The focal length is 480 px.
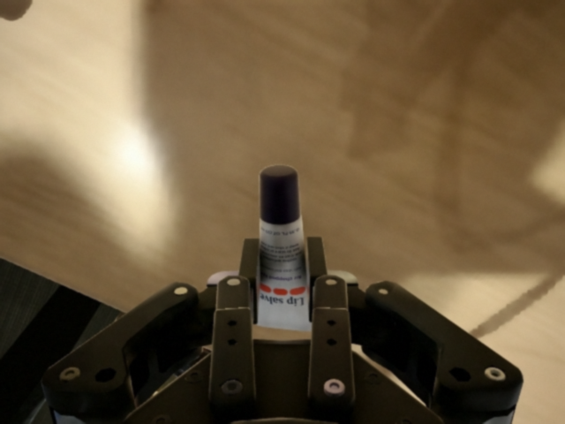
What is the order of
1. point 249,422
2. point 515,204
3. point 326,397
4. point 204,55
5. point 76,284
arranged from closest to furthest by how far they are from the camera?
point 249,422 → point 326,397 → point 204,55 → point 515,204 → point 76,284

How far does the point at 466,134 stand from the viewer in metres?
0.26

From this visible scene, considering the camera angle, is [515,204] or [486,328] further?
[486,328]

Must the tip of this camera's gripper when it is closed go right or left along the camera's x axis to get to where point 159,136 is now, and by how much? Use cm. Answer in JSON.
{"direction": "left", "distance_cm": 6.8}

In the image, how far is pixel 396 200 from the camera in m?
0.28

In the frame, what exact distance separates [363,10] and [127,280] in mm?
206

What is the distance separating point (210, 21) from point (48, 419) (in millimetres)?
1451

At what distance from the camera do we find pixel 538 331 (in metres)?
0.31

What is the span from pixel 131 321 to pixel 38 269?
6.84 inches

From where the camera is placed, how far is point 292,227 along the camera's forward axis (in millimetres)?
197

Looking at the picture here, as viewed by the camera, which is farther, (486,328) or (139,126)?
(486,328)

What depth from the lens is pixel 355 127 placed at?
0.849ft

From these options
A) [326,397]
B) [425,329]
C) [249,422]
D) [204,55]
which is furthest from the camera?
[204,55]

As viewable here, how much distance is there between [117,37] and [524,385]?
1.108 feet

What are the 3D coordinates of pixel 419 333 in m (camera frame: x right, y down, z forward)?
(0.043, 0.038, 0.150)

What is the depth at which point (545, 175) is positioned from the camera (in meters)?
0.27

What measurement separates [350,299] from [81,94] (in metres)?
0.18

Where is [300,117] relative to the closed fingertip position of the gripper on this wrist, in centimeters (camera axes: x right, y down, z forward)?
(1.0, -7.2, 3.6)

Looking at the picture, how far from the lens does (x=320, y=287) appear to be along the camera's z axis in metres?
0.17

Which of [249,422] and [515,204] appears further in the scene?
[515,204]

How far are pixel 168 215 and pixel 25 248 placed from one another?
0.09 meters

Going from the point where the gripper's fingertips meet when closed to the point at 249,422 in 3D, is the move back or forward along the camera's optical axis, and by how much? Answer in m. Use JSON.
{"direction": "back", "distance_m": 0.133}

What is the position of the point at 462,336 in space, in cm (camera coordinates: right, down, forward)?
(5.5, 3.8, 14.5)

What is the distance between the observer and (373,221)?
28.0cm

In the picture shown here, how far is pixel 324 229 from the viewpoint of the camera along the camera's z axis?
282mm

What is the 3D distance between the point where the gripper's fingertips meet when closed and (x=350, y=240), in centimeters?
7.7

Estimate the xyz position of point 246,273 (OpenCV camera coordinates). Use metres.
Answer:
(-0.014, 0.024, 0.185)
